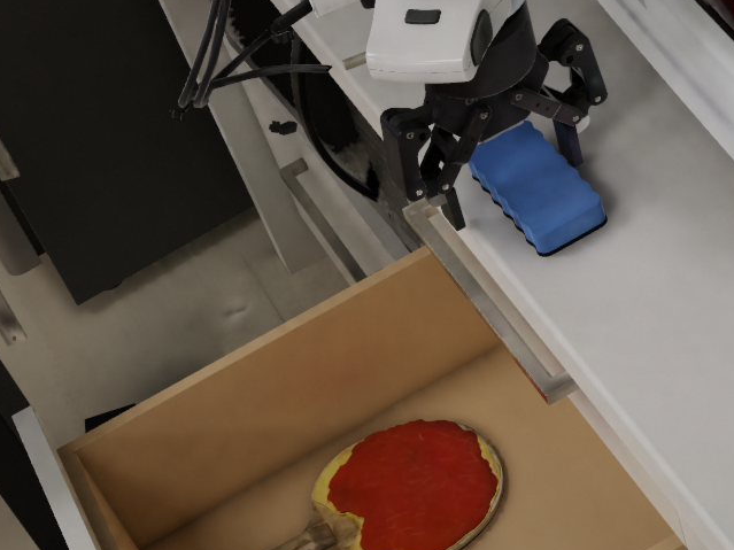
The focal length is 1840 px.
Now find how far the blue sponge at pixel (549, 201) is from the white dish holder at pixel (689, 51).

about 0.14 m

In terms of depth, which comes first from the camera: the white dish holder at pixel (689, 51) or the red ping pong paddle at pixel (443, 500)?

the white dish holder

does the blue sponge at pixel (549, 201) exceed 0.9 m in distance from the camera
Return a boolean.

true

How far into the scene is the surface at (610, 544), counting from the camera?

about 1.50 m

